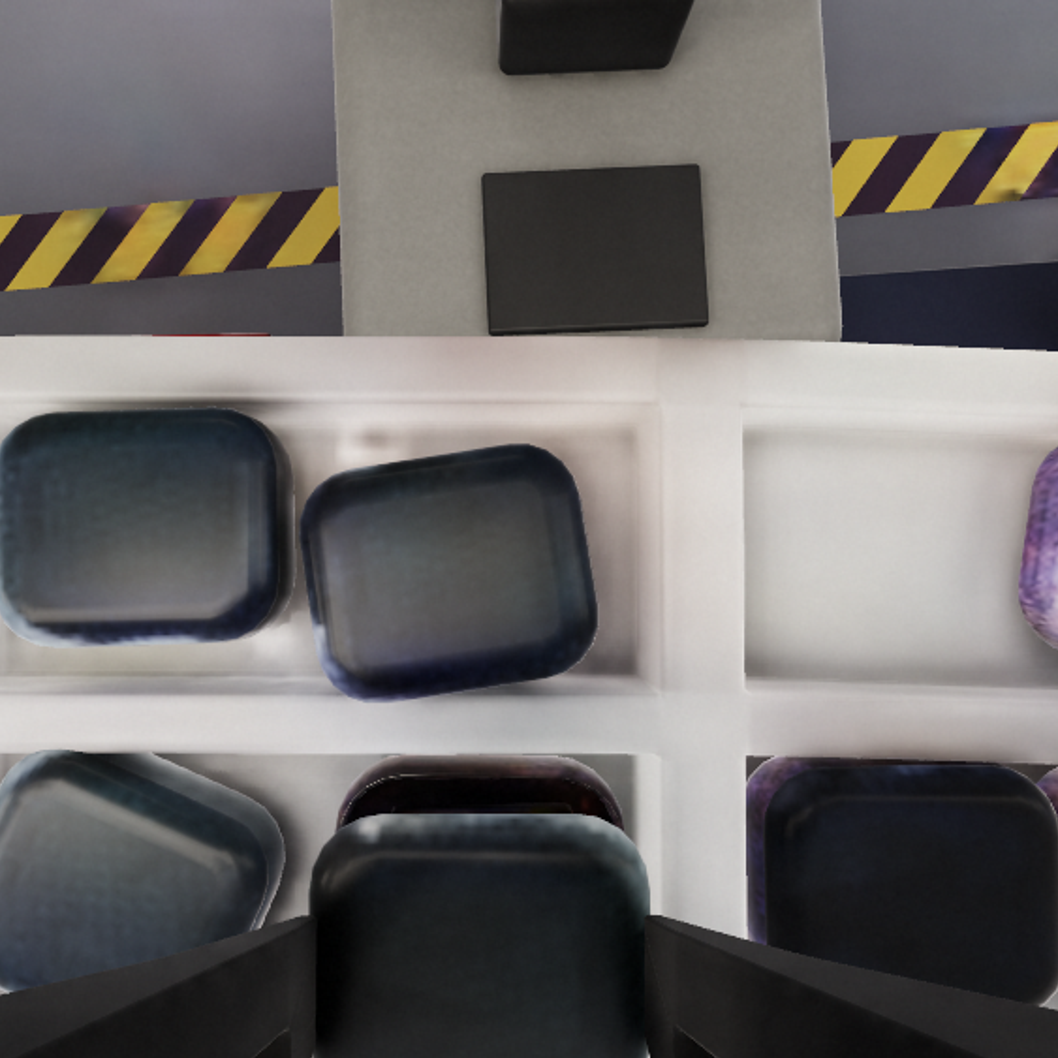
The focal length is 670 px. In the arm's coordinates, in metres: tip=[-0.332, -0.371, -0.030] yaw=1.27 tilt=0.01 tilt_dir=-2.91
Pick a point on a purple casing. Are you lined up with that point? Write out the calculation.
Purple casing: at (1036, 570)
Where the gripper would land: (479, 912)
Error right in the picture ≈ 0.094 m
Error up in the picture ≈ 0.053 m
Picture right, in the arm's axes = (cos(yaw), sin(yaw)) = (cos(1.27), sin(1.27)) = (0.296, 0.955)
Picture up, in the arm's axes = (-sin(yaw), cos(yaw)) = (-0.955, 0.296)
Move = error right × picture right + error up × picture up = 0.094 × (0.296, 0.955) + 0.053 × (-0.955, 0.296) = (-0.023, 0.105) m
New position = tip + move = (-0.332, -0.371) + (-0.023, 0.105) = (-0.355, -0.266) m
Length of the move = √((-0.023)² + 0.105²) = 0.107 m
Lined up (within 0.02 m)? 0.107 ≥ 0.02, so no
